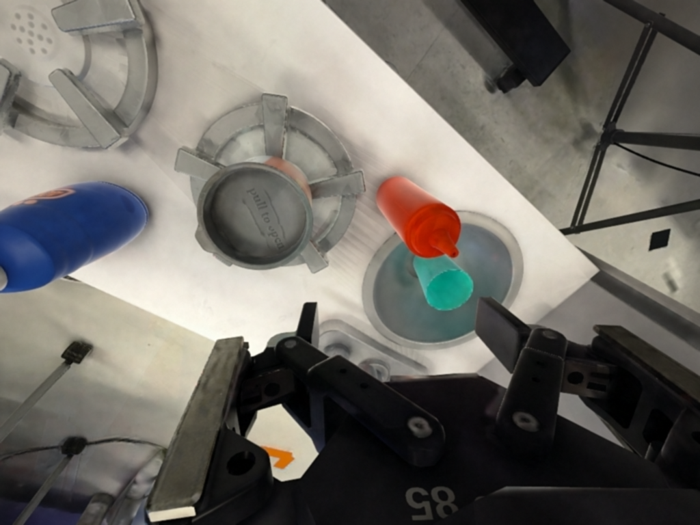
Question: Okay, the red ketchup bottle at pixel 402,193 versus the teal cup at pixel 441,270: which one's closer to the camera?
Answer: the red ketchup bottle

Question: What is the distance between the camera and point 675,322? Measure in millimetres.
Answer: about 263 mm

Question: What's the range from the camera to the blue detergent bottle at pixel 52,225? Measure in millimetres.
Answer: about 170 mm

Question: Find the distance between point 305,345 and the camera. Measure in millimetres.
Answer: about 110 mm

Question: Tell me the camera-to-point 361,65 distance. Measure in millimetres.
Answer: about 210 mm

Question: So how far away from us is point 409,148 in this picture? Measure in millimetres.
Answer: about 239 mm

